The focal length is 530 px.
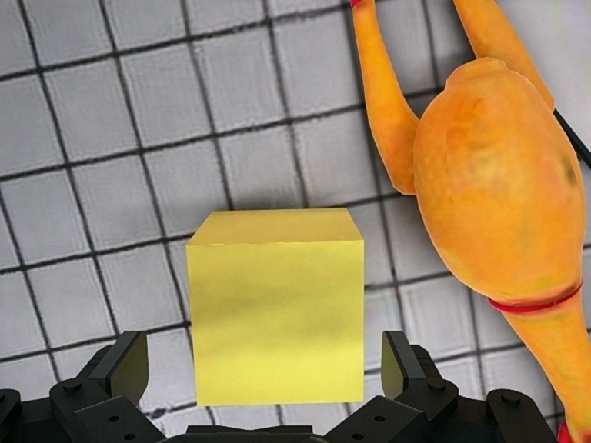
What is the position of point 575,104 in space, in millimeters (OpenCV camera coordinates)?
(140, -58, 262)

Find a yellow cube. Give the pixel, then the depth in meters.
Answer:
(282, 332), 0.215 meters

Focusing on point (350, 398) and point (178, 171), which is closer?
point (350, 398)

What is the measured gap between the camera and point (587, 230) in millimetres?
280

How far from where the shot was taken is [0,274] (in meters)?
0.285

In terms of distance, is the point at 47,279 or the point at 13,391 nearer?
the point at 13,391

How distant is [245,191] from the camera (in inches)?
10.81

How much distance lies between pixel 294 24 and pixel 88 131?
11.7 cm

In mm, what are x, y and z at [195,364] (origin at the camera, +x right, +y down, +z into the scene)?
(-41, 60, 218)

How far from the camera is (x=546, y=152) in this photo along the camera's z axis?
0.210 meters

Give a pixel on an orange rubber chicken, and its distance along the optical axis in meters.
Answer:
(516, 256), 0.221 meters

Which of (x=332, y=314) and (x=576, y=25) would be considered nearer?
(x=332, y=314)

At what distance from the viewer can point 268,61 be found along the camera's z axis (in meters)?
0.261

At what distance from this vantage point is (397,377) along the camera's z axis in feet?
0.530

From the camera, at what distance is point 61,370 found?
0.295m

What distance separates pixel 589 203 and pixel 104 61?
0.853ft

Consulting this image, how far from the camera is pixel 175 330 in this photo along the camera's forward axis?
11.49 inches

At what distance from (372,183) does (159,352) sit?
150 millimetres

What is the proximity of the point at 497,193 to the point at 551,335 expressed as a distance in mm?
88
